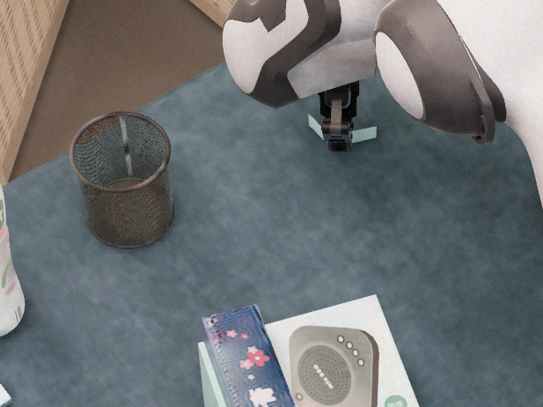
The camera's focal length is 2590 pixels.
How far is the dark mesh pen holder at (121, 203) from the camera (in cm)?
242.1
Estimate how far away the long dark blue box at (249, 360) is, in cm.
223.1
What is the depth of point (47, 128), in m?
3.424
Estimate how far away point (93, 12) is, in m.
3.547
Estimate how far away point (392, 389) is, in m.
2.195
